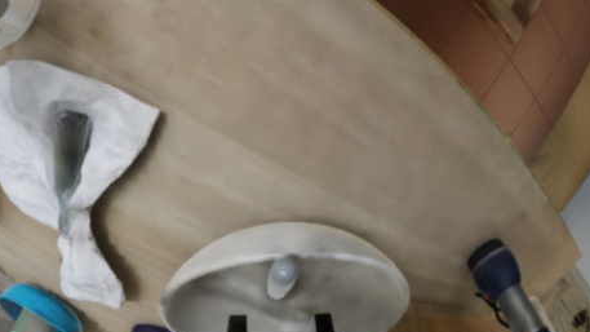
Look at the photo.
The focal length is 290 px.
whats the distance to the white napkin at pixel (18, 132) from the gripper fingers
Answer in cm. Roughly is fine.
The distance from the fingertips to the white napkin at pixel (18, 132) is 19 cm.

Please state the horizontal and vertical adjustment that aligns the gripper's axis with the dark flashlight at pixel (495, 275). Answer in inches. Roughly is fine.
Aligning the claw with the dark flashlight at pixel (495, 275) in the gripper's own frame takes 7 in to the right and 2 in down.

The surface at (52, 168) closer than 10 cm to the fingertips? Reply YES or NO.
NO.

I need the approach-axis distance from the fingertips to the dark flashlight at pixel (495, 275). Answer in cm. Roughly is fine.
Along where the gripper points, the separation between its tips and the dark flashlight at pixel (495, 275) is 5 cm.

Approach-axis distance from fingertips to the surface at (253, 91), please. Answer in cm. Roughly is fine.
The forward offset of the surface at (253, 91) from the gripper's fingertips along the approach axis is 5 cm.

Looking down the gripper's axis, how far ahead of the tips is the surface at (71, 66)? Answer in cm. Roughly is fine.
The axial distance from the jaws to the surface at (71, 66) is 5 cm.

